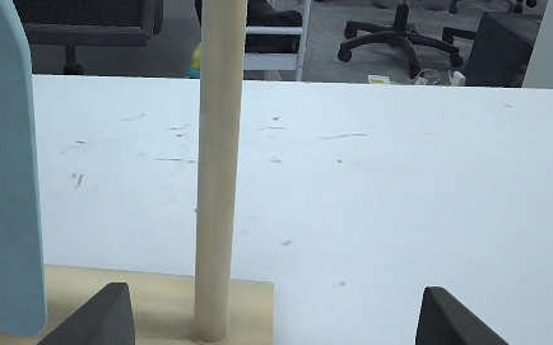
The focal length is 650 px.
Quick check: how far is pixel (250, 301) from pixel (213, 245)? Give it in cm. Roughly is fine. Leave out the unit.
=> 6
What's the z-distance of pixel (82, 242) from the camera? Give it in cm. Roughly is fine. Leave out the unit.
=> 37
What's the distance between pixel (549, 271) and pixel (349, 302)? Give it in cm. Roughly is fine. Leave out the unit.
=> 13
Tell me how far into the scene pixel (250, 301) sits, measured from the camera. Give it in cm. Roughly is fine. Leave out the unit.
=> 32
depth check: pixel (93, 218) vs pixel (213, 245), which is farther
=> pixel (93, 218)
